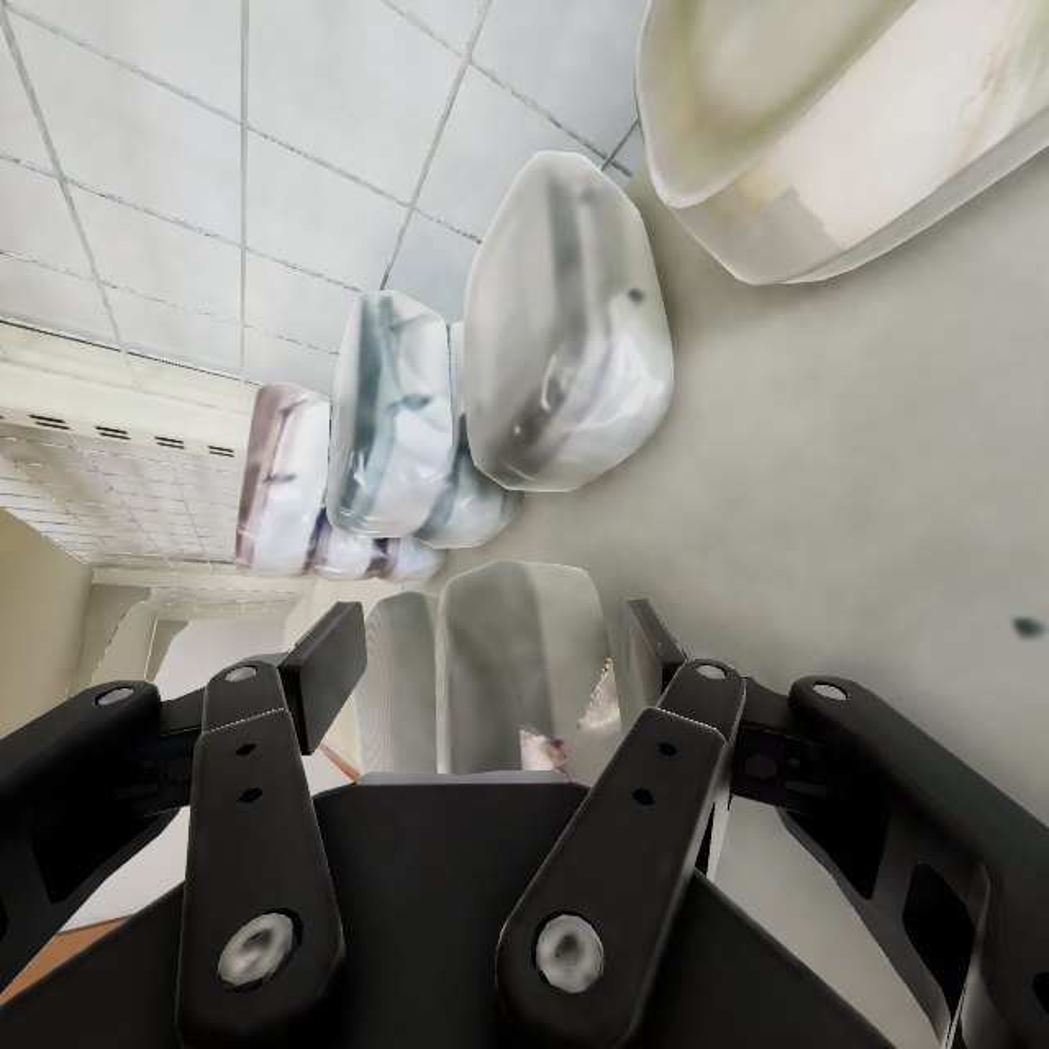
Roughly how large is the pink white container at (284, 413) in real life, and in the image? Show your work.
Physical size ≈ 12.9 cm
Opposite edges: (274, 578), (295, 385)
Size in the image = √((295 − 274)² + (578 − 385)²) = 194 px
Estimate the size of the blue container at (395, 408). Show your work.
Physical size ≈ 12.7 cm
Opposite edges: (385, 537), (400, 293)
Size in the image = √((400 − 385)² + (537 − 293)²) = 244 px
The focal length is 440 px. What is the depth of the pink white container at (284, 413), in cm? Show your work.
Distance = focal length × physical size / size in the image = 440 × 12.9 / 194 = 29.3 cm
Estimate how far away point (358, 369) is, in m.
0.21
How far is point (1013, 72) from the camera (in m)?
0.06
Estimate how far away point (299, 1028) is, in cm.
3.3
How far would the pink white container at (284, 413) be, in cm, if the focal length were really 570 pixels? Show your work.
Distance = focal length × physical size / size in the image = 570 × 12.9 / 194 = 37.9 cm
